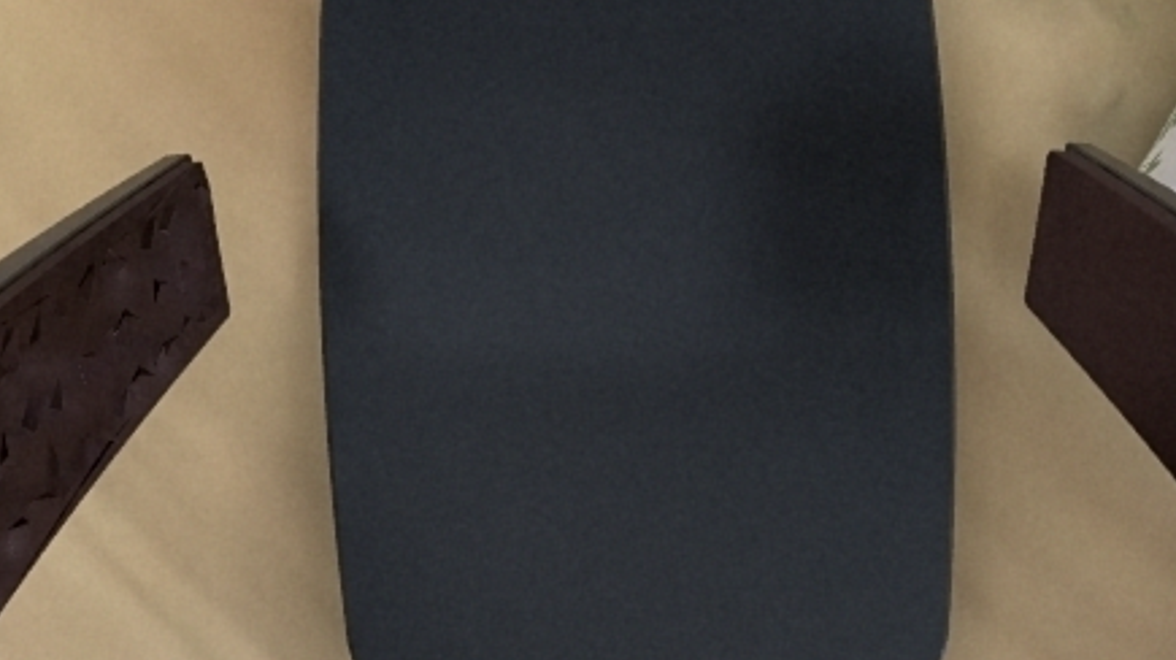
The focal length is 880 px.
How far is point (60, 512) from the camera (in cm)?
6.2
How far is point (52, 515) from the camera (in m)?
0.06
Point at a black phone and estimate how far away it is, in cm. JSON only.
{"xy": [625, 466], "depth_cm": 11.5}
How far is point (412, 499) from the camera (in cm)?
11.5
